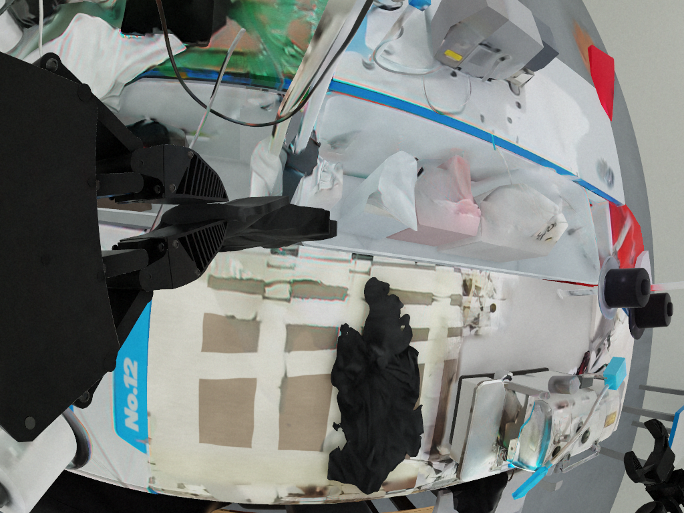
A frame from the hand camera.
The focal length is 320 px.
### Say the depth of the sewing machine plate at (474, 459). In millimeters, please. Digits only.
513

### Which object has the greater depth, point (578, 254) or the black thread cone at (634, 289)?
point (578, 254)

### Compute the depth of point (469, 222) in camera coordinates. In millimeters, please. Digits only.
851

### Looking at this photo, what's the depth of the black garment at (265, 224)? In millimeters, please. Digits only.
273

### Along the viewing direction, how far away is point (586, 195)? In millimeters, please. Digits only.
893

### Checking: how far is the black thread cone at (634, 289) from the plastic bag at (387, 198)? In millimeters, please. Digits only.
562

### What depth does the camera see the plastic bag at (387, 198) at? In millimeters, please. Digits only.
706

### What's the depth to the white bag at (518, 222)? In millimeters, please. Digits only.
835

